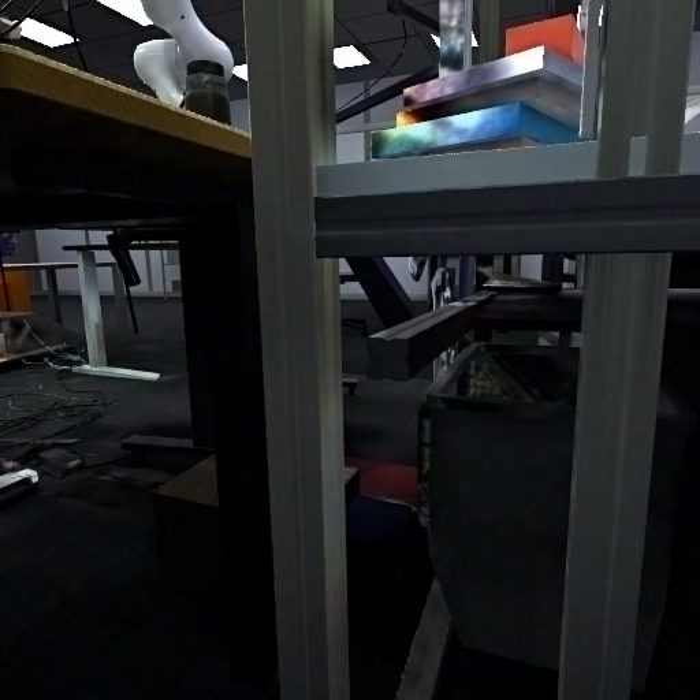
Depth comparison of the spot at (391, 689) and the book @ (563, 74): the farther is the spot at (391, 689).
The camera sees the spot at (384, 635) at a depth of 88 cm.
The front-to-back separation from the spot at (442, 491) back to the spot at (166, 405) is 146 cm.
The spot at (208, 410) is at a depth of 151 cm.
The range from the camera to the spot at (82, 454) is 171 cm.
